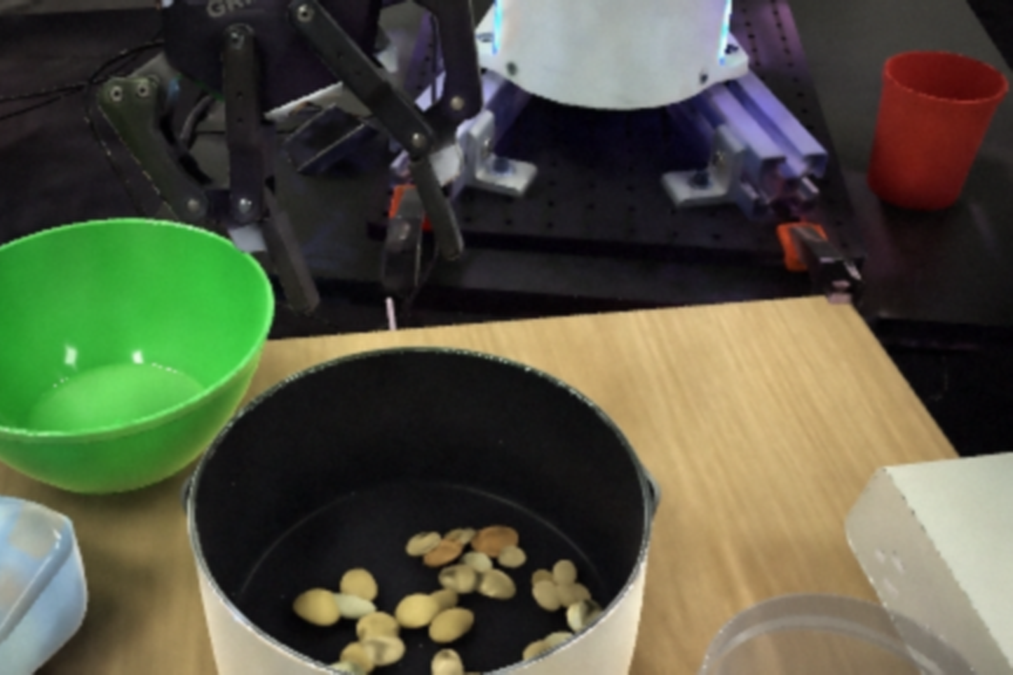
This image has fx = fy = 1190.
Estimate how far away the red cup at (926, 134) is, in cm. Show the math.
Physical size ~ 10.4 cm
Endpoints: (902, 207), (953, 54)
Size in the image = sqrt((953 - 902)**2 + (207 - 54)**2) = 161 px
Distance = focal length * physical size / size in the image = 1190 * 10.4 / 161 = 76.9 cm
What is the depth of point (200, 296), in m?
0.588
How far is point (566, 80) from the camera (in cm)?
74.6
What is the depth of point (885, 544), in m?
0.471
